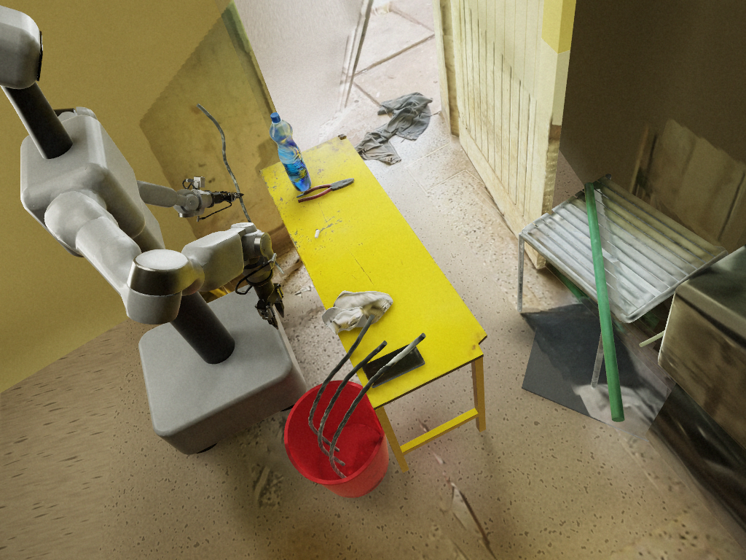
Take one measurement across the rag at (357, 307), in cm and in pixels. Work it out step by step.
True size ~ 21.2 cm
Edge pixels: (322, 317), (391, 298)
Size in pixels = sqrt((391 - 322)**2 + (317 - 298)**2) = 72 px
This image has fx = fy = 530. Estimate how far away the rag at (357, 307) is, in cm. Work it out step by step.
Depth = focal length * true size / size in pixels = 530 * 21.2 / 72 = 156.1 cm
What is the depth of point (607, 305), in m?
1.472
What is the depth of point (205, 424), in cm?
181.3
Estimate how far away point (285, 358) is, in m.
1.858
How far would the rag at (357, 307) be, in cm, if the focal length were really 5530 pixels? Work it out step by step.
Depth = focal length * true size / size in pixels = 5530 * 21.2 / 72 = 1628.3 cm
